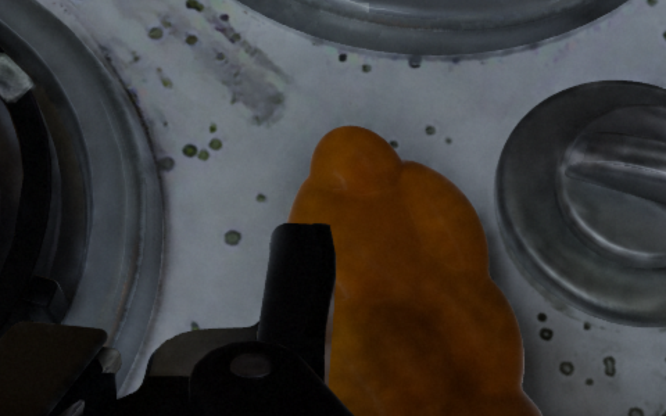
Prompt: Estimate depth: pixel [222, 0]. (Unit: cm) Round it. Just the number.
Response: 26

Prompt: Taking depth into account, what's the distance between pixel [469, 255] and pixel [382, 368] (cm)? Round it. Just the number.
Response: 3

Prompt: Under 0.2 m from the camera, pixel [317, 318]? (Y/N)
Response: Y.

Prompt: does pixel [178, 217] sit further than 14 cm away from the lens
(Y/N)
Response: Y.

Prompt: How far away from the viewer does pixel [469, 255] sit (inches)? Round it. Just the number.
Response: 9

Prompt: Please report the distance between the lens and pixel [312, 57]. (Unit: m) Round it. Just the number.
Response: 0.26

